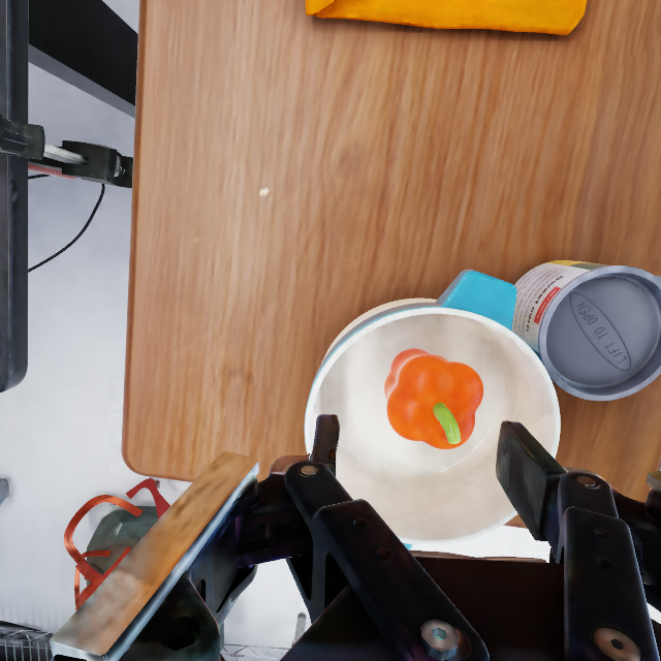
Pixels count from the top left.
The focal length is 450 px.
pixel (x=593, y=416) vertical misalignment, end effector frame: Down by 3.6 cm
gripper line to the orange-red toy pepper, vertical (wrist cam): Up by 0.3 cm
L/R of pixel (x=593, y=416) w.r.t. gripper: Right
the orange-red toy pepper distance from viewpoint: 21.8 cm
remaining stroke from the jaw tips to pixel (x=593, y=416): 11.0 cm
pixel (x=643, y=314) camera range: 21.8 cm
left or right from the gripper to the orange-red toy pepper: Right
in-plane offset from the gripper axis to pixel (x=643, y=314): Right by 11.8 cm, up by 3.6 cm
